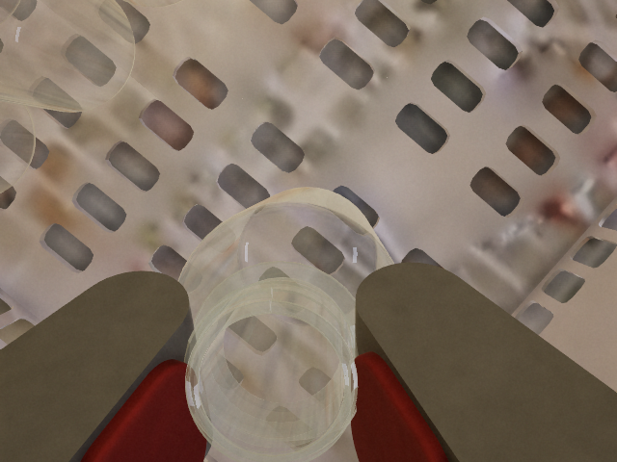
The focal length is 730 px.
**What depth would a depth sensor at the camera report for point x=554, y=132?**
30.9 cm.

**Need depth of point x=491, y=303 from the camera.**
11.6 cm.

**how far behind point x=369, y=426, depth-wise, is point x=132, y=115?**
19.2 cm.

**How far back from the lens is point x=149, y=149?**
31.0 cm.

